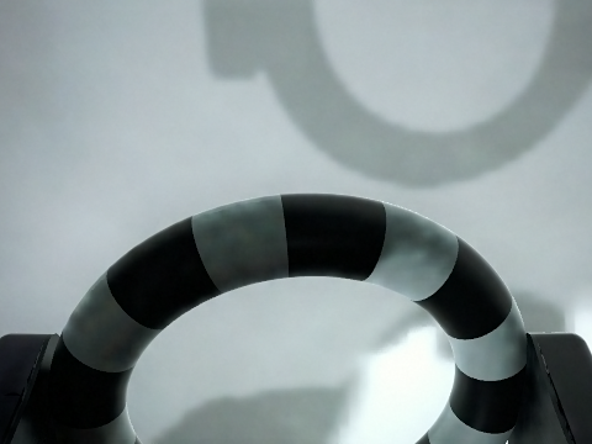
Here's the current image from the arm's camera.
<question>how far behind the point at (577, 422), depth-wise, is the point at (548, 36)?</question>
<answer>51 millimetres, approximately.</answer>
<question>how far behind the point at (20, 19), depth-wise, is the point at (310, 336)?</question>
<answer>31 millimetres, approximately.</answer>
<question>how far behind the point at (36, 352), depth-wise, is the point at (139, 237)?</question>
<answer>61 millimetres, approximately.</answer>
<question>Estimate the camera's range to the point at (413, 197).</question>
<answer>Estimated at 152 millimetres.</answer>
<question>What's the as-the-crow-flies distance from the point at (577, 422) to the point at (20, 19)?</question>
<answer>Close to 107 millimetres.</answer>
